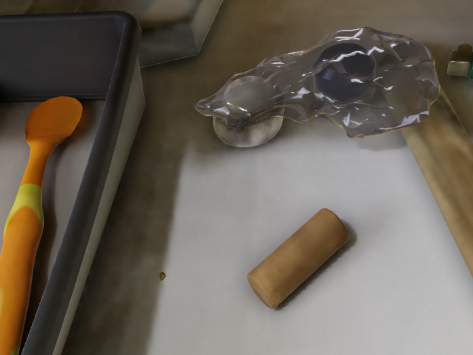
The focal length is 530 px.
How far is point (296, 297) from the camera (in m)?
0.204
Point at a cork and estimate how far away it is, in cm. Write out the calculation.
Position in the image: (281, 267)
Endpoints: (256, 295), (339, 218)
Size in the image = sqrt((339 - 256)^2 + (295 - 218)^2) = 113 px
Real size: about 4.3 cm
Depth = focal length * real size / size in the image = 530 * 4.3 / 113 = 20.2 cm
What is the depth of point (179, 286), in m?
0.215
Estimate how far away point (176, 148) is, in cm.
26.5
